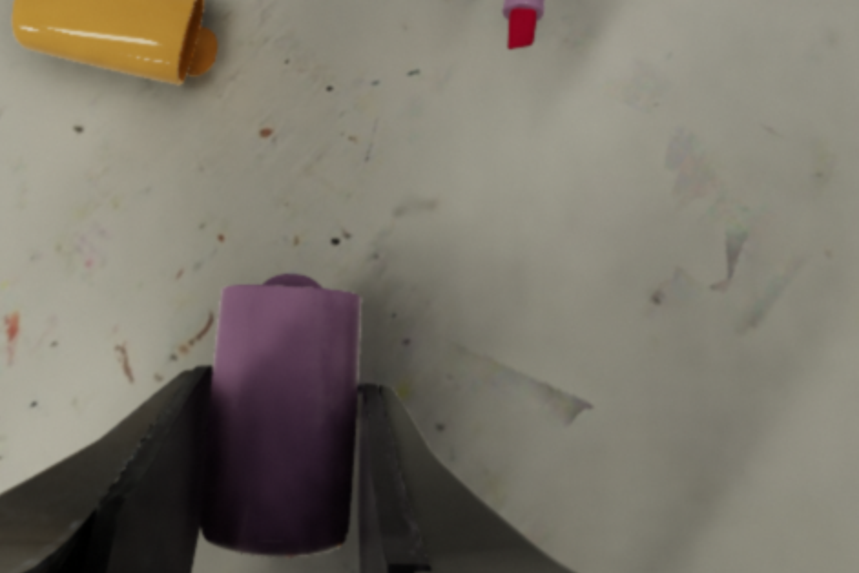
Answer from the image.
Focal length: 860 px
The yellow orange pen cap seen at <132, 11>: how far in front of the fingers, along the direction the hand points? Give it in cm. About 8.8 centimetres
How far left or right of the fingertips is the yellow orange pen cap seen at <132, 11>? Give it in cm. Left by 4.3 centimetres
